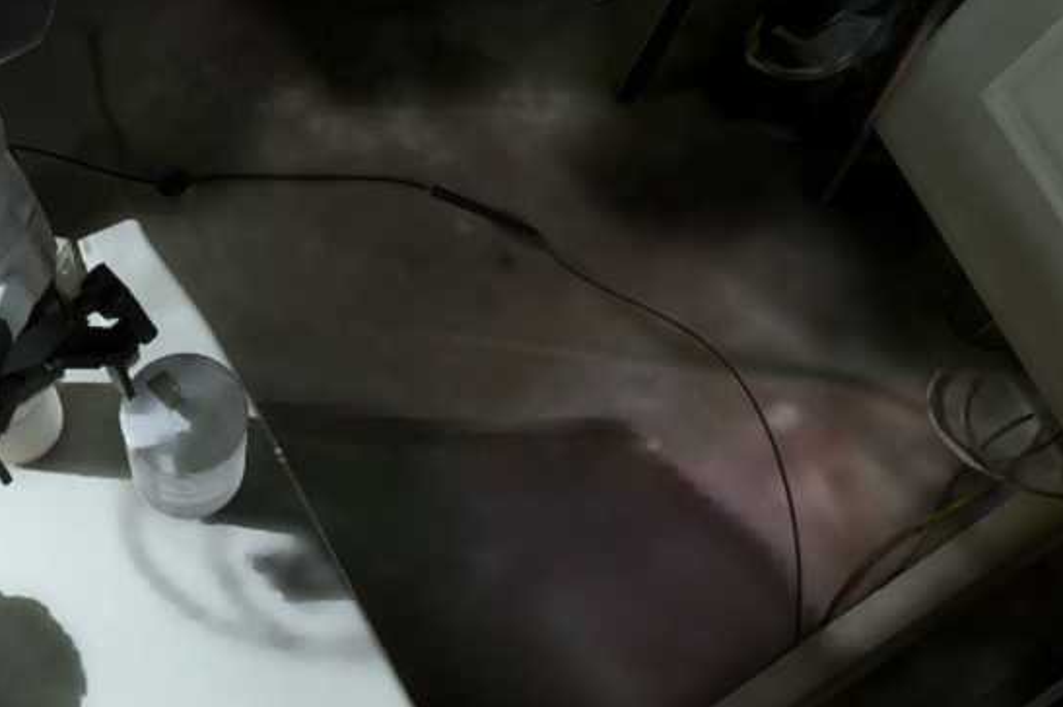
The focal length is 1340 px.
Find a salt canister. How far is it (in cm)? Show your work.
Position in the image: (205, 451)
Opposite edges: (124, 436), (246, 436)
Size in pixels = 246 - 124 = 122 px
Physical size ≈ 8.0 cm
Distance from the camera = focal length · physical size / size in pixels = 1340 · 8.0 / 122 = 87.9 cm
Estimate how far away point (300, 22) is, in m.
2.215
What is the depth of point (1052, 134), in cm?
171.2
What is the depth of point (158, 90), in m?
2.149
